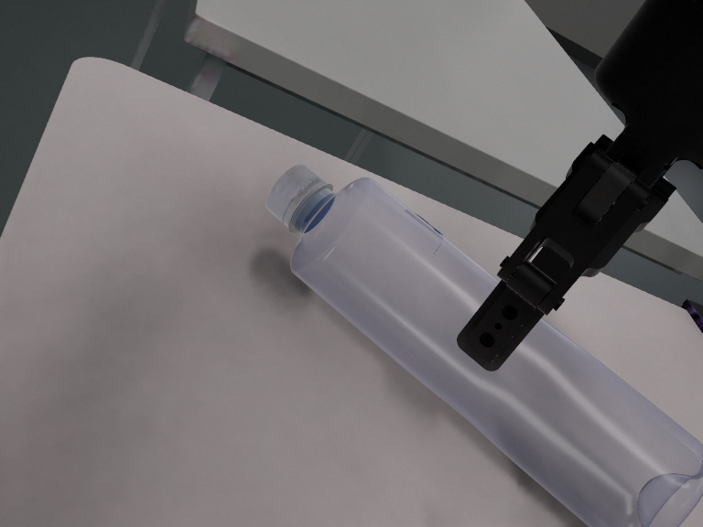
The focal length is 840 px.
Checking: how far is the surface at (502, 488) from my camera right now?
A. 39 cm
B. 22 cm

A

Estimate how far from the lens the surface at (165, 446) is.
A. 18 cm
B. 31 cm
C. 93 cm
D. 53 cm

B

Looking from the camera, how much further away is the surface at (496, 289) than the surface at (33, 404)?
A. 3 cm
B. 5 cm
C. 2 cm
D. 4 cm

B

